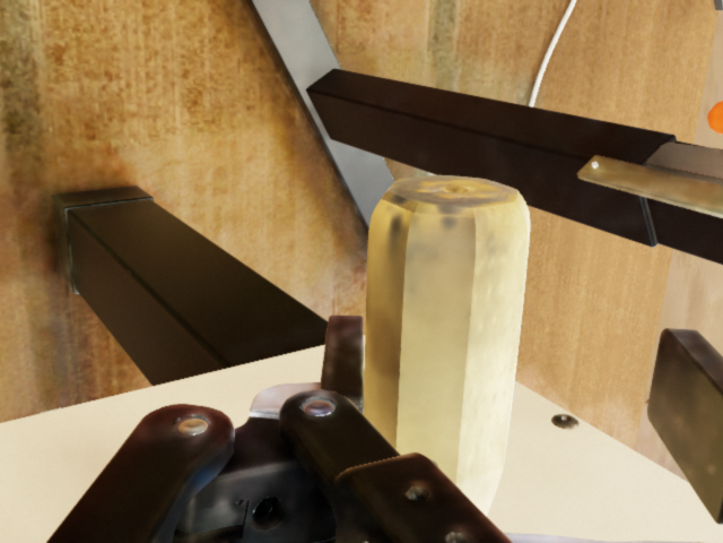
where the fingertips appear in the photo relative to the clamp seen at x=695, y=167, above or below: Below.
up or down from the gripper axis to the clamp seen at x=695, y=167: Down.
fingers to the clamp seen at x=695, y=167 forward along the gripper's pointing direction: 27 cm.
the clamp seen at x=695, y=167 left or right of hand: Right.
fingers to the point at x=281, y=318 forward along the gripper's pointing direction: 40 cm.
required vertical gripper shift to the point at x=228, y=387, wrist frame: 14 cm down.
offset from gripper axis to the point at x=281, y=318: 9 cm left, 16 cm down.
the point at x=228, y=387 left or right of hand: Left.
